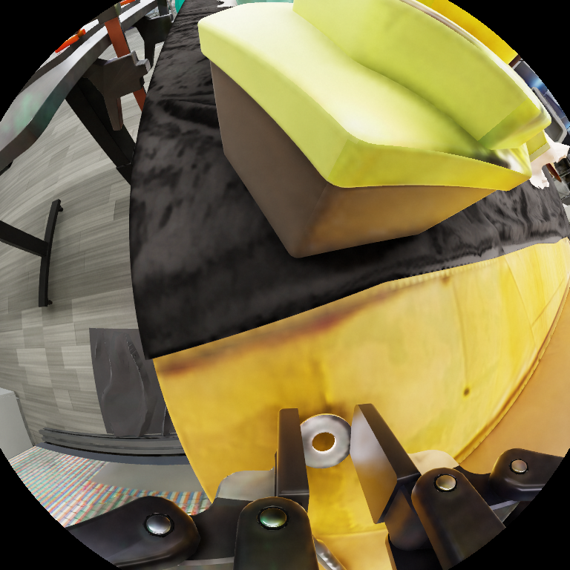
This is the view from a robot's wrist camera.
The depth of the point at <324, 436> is 7.5 cm.
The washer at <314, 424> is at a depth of 6.9 cm.
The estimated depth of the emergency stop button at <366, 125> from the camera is 2.1 cm.
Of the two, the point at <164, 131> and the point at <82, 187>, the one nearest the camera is the point at <164, 131>.
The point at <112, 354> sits 79.9 cm from the camera.
